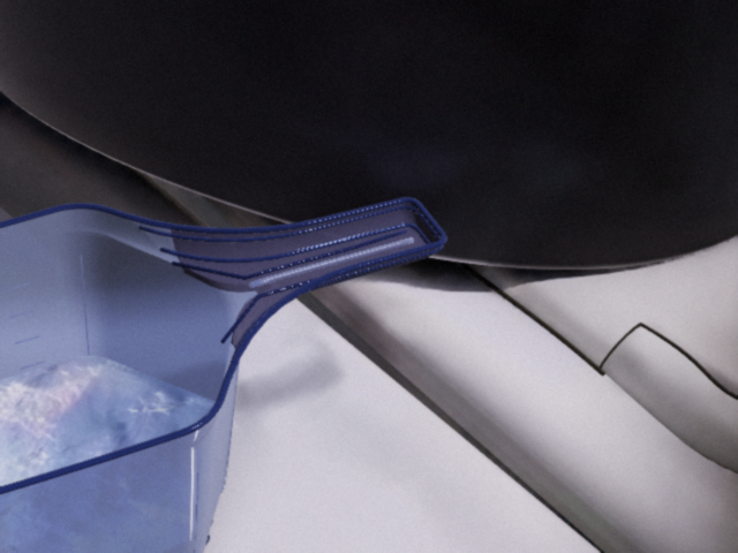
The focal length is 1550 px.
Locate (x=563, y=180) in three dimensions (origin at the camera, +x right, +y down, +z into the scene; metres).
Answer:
(0.046, -0.023, 0.365)

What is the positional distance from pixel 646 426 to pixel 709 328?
0.030 metres

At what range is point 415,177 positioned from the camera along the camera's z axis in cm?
37.2

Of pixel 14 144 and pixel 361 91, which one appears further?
pixel 14 144

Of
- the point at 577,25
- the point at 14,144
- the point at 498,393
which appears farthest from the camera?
the point at 14,144

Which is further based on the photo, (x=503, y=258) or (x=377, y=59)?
(x=503, y=258)

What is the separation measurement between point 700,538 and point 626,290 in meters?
0.069

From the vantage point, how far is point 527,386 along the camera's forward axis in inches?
14.98

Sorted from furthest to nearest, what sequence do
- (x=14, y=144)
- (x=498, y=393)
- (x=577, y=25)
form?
(x=14, y=144) → (x=498, y=393) → (x=577, y=25)

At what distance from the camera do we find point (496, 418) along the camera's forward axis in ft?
1.237

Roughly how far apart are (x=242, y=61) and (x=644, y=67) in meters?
0.093

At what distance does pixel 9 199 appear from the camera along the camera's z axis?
419 mm

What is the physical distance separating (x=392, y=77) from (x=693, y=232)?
3.57 inches

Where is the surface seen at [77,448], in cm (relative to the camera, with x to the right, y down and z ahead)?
(-6.0, 3.6, 32.0)

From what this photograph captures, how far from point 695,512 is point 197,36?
0.160 m

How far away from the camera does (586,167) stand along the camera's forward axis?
0.362 meters

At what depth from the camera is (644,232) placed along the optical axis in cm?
38.1

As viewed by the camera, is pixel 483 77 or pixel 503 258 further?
pixel 503 258

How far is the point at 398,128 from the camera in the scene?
36.1 centimetres

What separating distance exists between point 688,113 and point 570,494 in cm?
9.3

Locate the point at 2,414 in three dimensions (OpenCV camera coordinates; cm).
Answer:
(-7.7, 2.9, 32.5)

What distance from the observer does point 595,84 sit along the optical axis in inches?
13.43

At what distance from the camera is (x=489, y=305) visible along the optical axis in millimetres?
398
